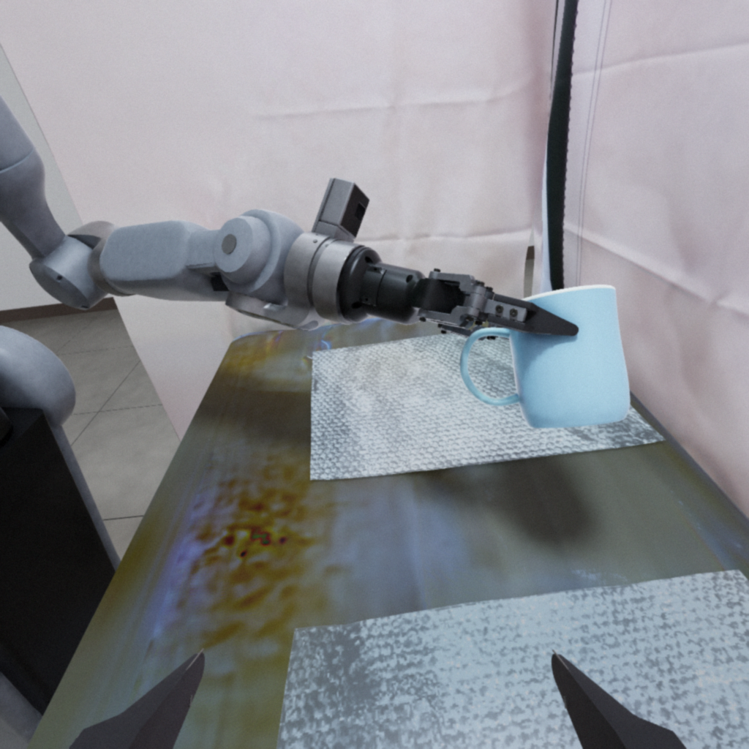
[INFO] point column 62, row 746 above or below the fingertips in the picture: below
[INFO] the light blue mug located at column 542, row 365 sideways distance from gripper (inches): 4.7 to the right
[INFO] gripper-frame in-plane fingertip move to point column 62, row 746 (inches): 8.8 to the left and 7.6 down
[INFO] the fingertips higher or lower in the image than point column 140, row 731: higher
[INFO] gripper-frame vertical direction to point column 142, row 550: down
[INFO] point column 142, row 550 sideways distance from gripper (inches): 9.3 to the left
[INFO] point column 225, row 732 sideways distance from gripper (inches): 4.1 to the left
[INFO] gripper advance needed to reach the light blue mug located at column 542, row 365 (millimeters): 174
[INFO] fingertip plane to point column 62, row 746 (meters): 0.155
